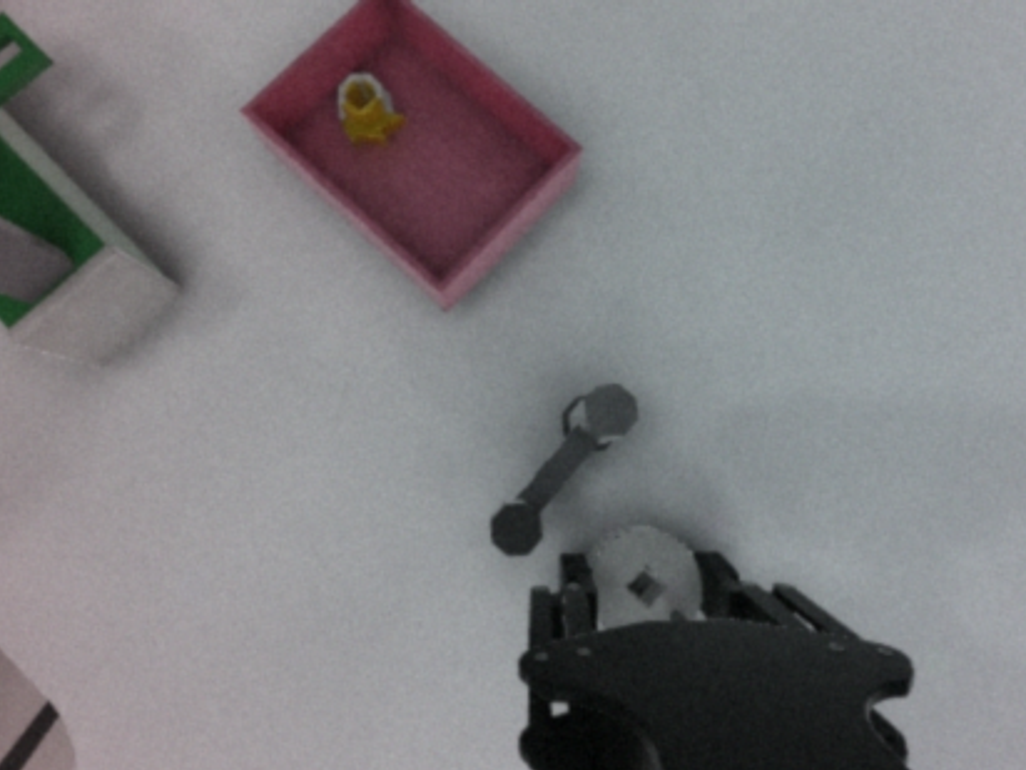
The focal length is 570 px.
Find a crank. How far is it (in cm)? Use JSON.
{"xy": [511, 537], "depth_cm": 15.2}
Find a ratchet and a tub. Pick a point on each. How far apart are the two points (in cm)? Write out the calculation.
Ratchet: at (374, 125), depth ≈ 21.9 cm
Tub: at (414, 193), depth ≈ 22.1 cm
Difference in the image plane ≈ 2.9 cm
Depth difference = 22.1 − 21.9 = 0.2 cm
Distance = √(difference in the image plane² + depth difference²) = √(2.9² + 0.2²) = 2.9 cm
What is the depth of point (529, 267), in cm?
22.2
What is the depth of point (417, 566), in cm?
20.6
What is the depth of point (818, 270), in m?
0.223
